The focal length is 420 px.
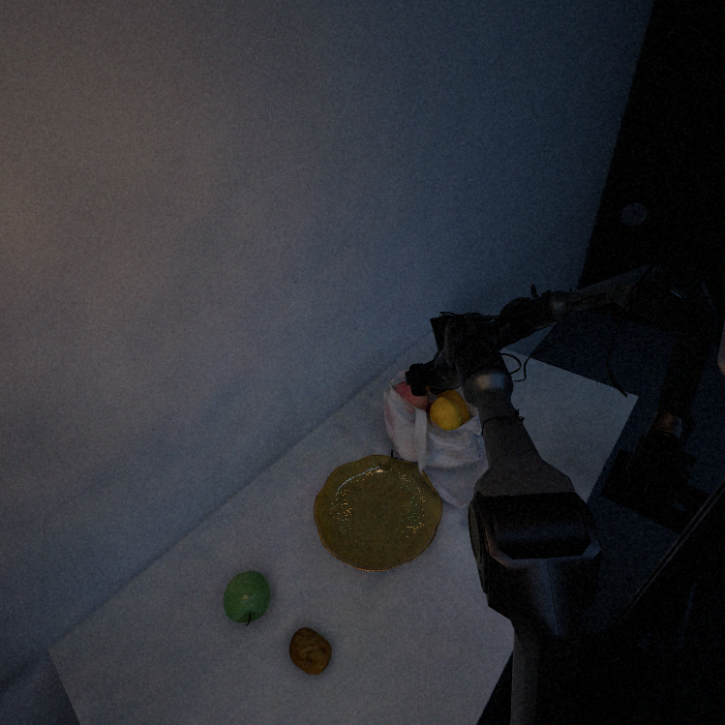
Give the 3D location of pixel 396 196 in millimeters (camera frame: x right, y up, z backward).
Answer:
(79, 383, -968)

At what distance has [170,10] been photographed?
0.508 m

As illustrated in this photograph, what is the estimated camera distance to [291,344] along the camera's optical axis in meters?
0.882

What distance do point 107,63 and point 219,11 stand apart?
0.171 m

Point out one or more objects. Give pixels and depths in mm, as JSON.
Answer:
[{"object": "green apple", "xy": [247, 593], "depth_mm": 671}, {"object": "brown oval produce", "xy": [309, 654], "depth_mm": 628}, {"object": "yellow lemon", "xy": [443, 407], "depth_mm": 868}, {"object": "amber glass plate", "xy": [374, 532], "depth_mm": 815}]

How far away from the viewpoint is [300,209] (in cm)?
77.0

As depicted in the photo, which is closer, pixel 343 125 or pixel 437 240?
pixel 343 125

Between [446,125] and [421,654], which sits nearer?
[421,654]

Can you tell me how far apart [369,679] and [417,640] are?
0.093m

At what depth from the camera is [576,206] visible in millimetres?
2075

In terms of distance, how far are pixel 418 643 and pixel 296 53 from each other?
3.102ft

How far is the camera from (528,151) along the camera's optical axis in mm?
1426

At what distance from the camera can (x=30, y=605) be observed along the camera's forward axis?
64.9 cm

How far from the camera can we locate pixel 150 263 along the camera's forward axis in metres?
0.600

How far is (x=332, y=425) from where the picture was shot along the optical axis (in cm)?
105.3

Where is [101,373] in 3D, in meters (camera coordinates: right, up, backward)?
(-0.374, -0.015, -0.603)

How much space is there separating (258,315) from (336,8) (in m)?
0.520

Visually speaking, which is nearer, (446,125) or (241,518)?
(241,518)
